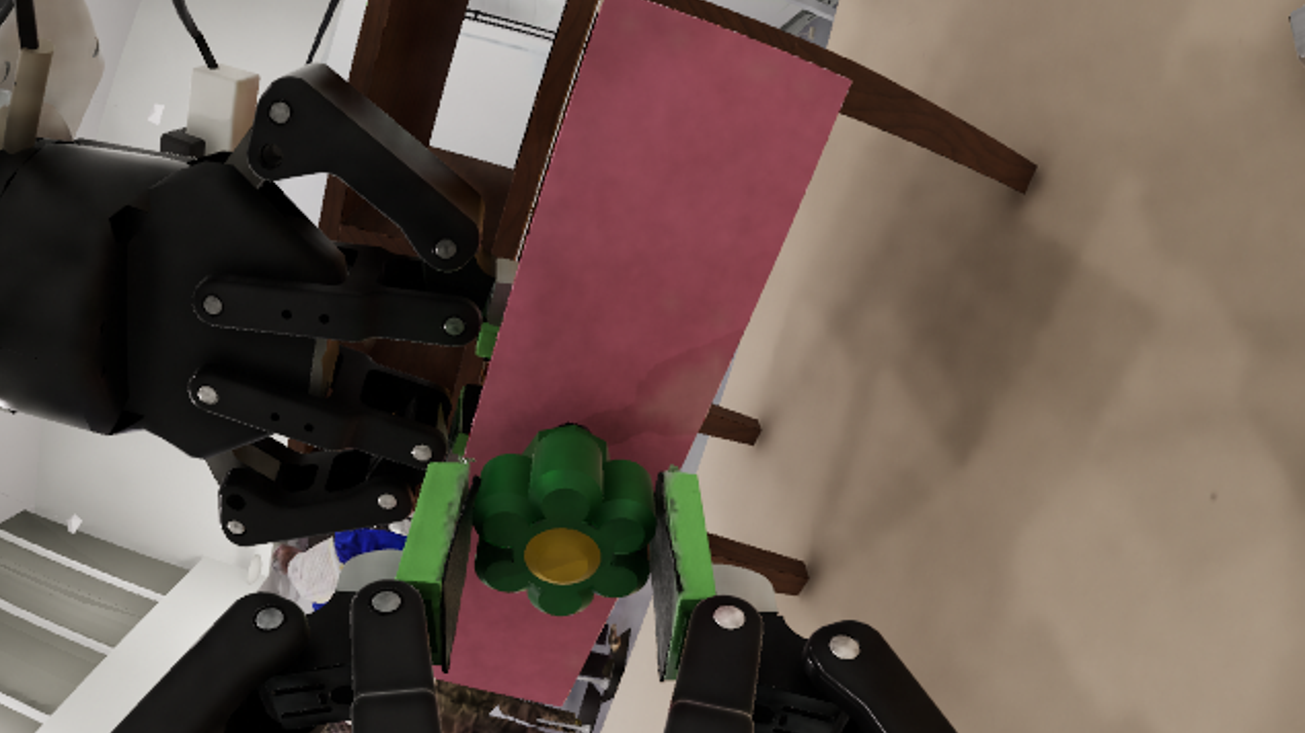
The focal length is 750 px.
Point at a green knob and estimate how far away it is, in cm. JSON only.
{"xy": [568, 506], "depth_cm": 13.7}
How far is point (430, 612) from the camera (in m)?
0.12
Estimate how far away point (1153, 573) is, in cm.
14.4
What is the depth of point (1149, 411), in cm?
15.8
